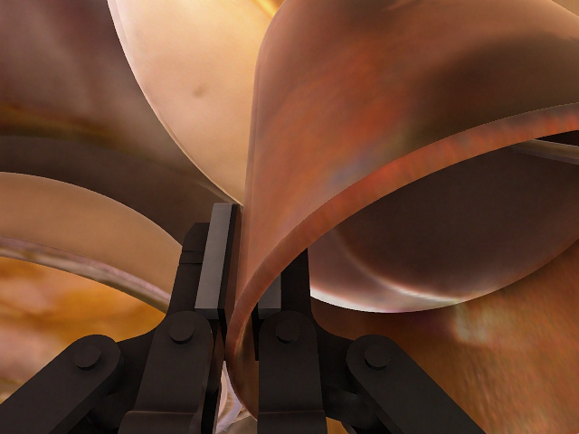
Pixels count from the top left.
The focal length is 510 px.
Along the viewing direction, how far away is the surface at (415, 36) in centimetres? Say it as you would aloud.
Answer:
Eleven centimetres.
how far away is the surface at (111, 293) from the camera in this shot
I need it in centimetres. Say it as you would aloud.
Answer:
Fifty-six centimetres.
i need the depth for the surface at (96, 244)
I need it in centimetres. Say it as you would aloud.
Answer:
Thirty-five centimetres.
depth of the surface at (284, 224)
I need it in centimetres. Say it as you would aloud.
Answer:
Nine centimetres.
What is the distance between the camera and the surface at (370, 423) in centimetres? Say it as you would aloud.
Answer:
Eleven centimetres.
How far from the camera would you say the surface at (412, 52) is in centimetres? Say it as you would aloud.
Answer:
Ten centimetres.
